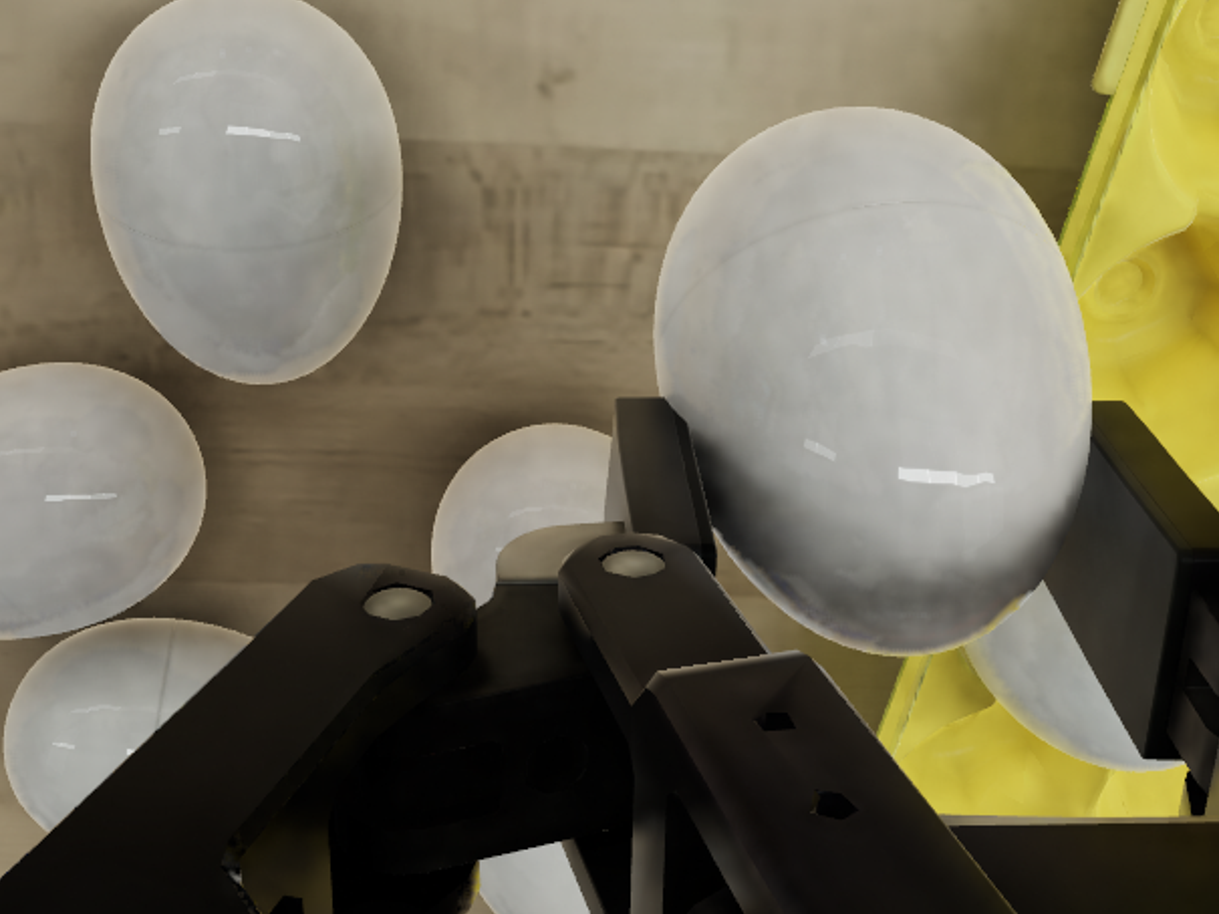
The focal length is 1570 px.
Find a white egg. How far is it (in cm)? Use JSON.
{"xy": [939, 413], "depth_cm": 14.3}
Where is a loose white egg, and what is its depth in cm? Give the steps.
Position in the image: (226, 87)
Opposite edges: (92, 185), (402, 185)
Size in pixels = 402 - 92 = 310 px
Real size: about 4.4 cm
Depth = focal length * real size / size in pixels = 1570 * 4.4 / 310 = 22.3 cm
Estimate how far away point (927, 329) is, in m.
0.145
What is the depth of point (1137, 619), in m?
0.144
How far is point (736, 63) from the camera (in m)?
0.253
